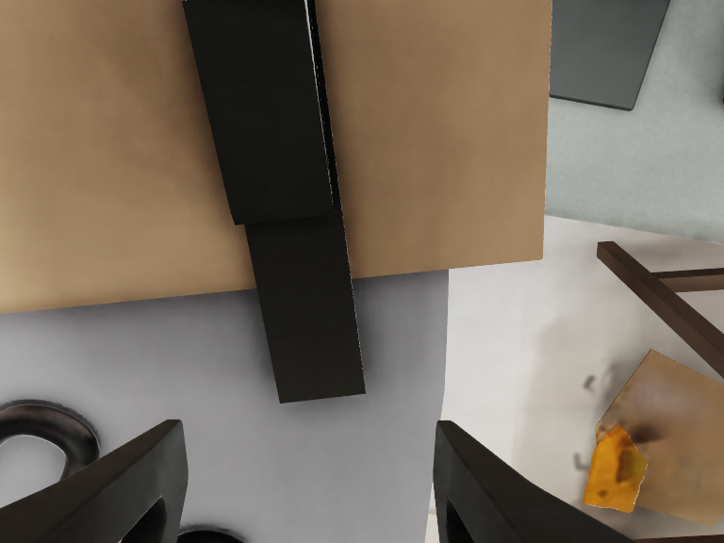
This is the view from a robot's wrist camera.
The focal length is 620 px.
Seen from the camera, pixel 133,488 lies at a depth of 89mm.
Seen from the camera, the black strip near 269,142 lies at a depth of 136mm.
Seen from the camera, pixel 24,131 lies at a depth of 142mm.
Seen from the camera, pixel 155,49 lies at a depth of 136mm.
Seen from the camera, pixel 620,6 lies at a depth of 631mm.
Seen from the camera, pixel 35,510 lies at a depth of 72mm.
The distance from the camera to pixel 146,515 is 103mm.
